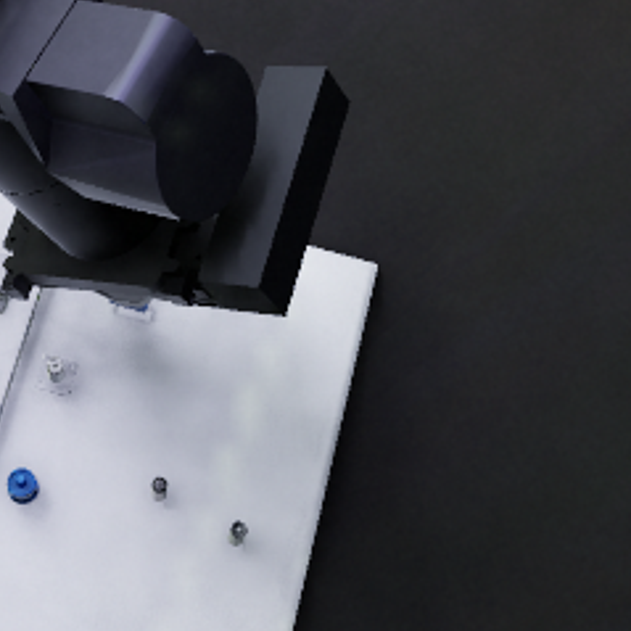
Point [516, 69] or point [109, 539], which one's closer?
point [109, 539]

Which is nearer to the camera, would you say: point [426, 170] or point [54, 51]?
point [54, 51]

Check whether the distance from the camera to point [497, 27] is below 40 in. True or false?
true

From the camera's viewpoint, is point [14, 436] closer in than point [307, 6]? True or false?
true

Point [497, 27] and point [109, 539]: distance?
13.9 in

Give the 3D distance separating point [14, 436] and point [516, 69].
13.2 in

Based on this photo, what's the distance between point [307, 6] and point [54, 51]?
14.2 in

